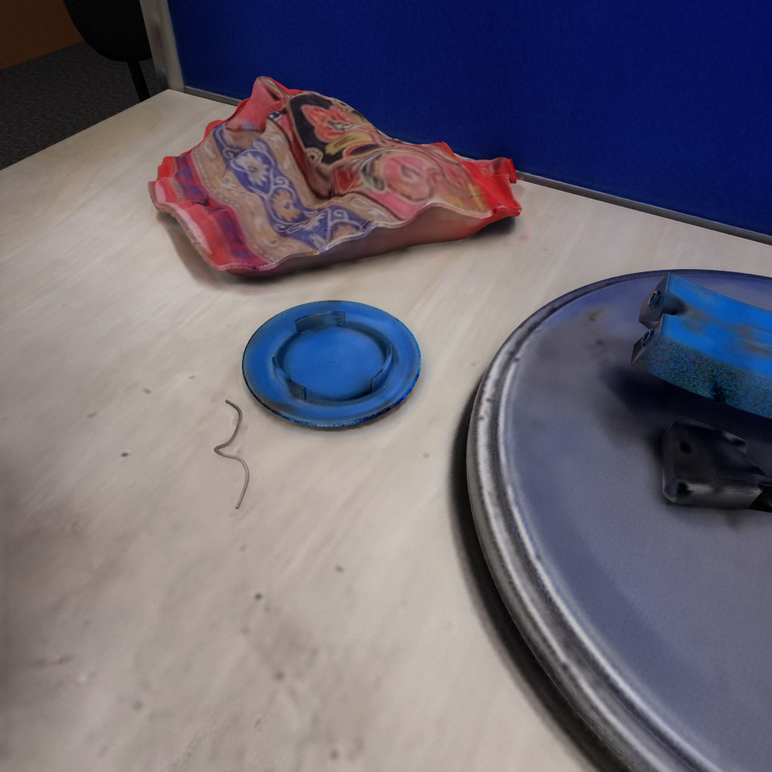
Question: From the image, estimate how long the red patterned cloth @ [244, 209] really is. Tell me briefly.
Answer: Somewhere around 0.132 m.

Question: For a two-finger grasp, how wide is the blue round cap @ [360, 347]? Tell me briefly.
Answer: Looks like 0.061 m.

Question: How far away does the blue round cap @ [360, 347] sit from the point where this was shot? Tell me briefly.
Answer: 0.209 m or so.

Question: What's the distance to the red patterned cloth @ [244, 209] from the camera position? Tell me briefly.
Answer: I'd estimate 0.233 m.

